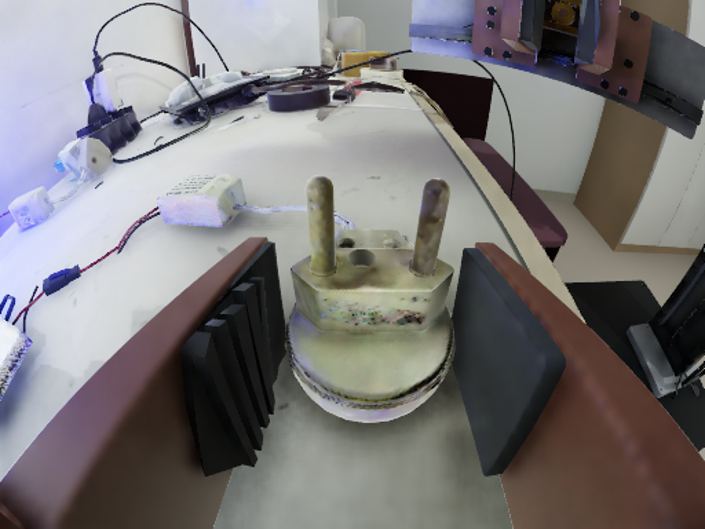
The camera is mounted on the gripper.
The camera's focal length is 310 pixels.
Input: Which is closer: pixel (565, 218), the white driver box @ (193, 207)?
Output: the white driver box @ (193, 207)
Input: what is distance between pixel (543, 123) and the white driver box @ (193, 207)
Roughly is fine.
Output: approx. 70 in
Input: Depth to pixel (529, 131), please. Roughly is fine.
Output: approx. 54 in
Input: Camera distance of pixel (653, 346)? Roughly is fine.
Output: approx. 16 in
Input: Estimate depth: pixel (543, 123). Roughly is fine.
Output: approx. 52 in
